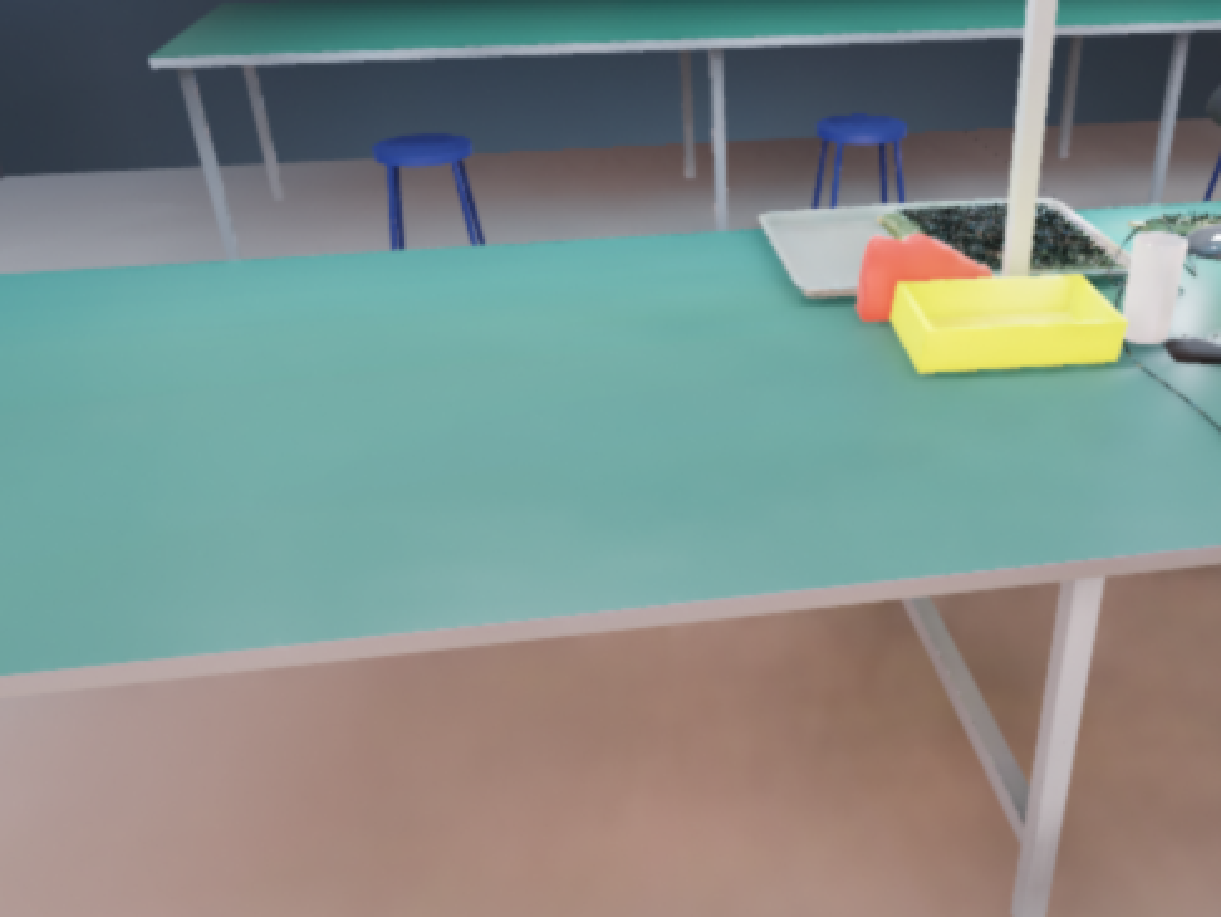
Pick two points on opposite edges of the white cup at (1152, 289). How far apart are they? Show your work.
Real size ≈ 16.5 cm
Edges: (1143, 344), (1162, 231)
Size in pixels = sqrt((1162 - 1143)^2 + (344 - 231)^2) = 115 px
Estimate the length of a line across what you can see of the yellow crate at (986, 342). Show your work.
Real size ≈ 33.6 cm
Edges: (894, 328), (1125, 317)
Size in pixels = sqrt((1125 - 894)^2 + (328 - 317)^2) = 231 px
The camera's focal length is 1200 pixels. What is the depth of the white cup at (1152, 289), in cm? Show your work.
Depth = focal length * real size / size in pixels = 1200 * 16.5 / 115 = 172.2 cm
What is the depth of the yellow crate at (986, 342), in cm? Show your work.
Depth = focal length * real size / size in pixels = 1200 * 33.6 / 231 = 174.5 cm
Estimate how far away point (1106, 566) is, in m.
1.311
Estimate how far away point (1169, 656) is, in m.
2.381
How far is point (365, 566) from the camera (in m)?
1.290
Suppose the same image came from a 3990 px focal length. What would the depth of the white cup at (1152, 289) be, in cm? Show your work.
Depth = focal length * real size / size in pixels = 3990 * 16.5 / 115 = 572.5 cm
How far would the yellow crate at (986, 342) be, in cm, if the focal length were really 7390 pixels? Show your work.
Depth = focal length * real size / size in pixels = 7390 * 33.6 / 231 = 1074.9 cm
